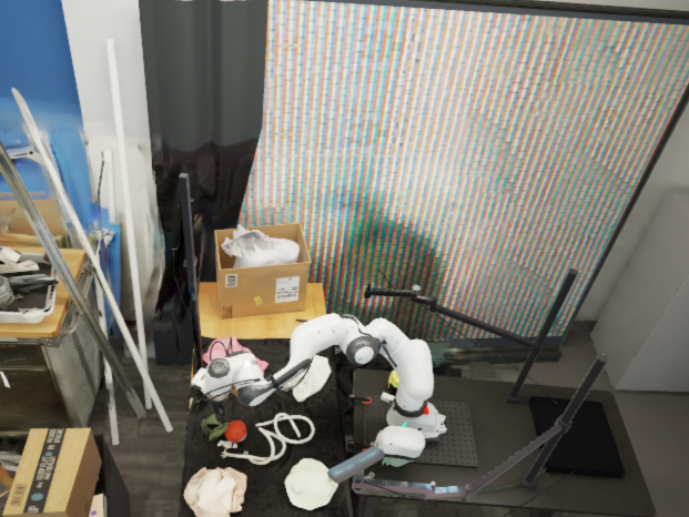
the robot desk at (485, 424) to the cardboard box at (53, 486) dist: 5.6 feet
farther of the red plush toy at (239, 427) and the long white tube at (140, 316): The long white tube
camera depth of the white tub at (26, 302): 8.4 feet
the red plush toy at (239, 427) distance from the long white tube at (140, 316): 3.4 feet
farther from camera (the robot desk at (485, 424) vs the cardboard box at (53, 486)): The robot desk
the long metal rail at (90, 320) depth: 9.0 feet
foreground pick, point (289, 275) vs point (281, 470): Point (281, 470)
